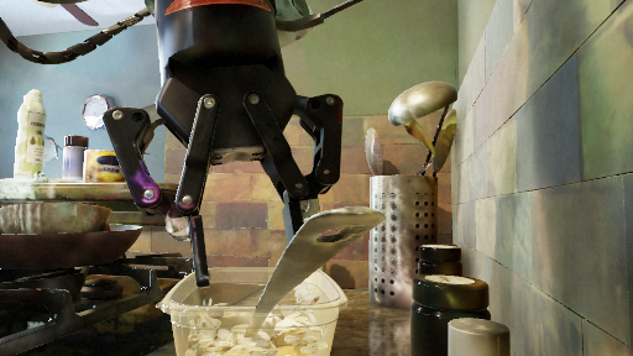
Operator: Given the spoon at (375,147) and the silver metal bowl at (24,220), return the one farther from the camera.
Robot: the spoon
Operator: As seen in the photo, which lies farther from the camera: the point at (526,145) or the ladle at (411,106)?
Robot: the ladle at (411,106)
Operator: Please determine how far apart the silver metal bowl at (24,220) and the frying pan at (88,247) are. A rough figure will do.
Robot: ~7 cm
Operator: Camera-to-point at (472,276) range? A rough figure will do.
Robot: ~43 cm
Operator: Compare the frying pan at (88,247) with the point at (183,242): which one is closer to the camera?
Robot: the frying pan at (88,247)
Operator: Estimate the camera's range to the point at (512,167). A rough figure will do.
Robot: ~26 cm
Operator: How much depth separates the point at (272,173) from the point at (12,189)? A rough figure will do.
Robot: ~53 cm
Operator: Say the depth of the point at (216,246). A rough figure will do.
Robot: ~75 cm
